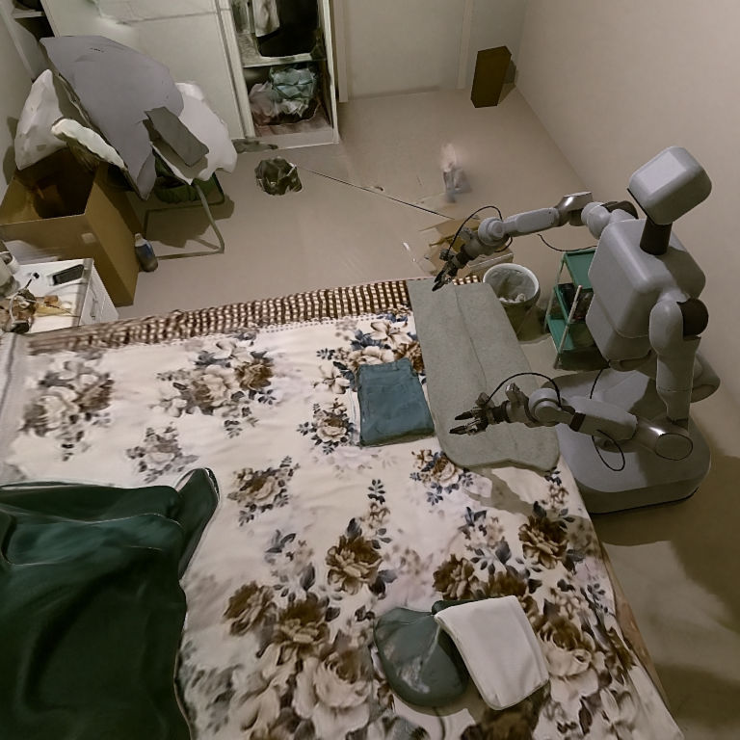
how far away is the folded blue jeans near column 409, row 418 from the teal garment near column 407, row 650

around 0.75 metres

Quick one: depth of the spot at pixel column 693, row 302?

around 1.53 metres

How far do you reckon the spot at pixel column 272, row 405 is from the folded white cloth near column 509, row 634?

around 1.09 metres

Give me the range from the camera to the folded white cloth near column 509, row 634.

around 1.55 metres

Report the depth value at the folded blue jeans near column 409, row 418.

around 2.04 metres

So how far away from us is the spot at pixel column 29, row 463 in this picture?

around 2.04 metres

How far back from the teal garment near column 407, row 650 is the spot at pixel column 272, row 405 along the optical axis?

around 0.61 metres

